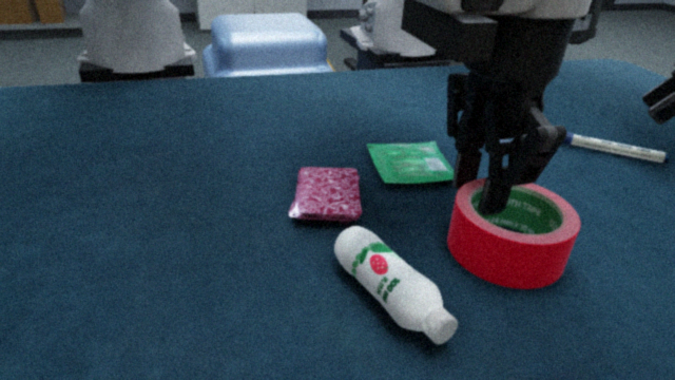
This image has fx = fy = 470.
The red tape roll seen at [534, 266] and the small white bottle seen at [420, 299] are 0.11 m apart.
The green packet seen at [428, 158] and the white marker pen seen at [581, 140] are 0.22 m apart.
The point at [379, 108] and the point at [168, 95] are 0.31 m apart.
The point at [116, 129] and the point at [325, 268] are 0.37 m apart.
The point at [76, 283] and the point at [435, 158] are 0.38 m apart.
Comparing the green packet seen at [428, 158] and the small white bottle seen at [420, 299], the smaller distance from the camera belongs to the small white bottle.
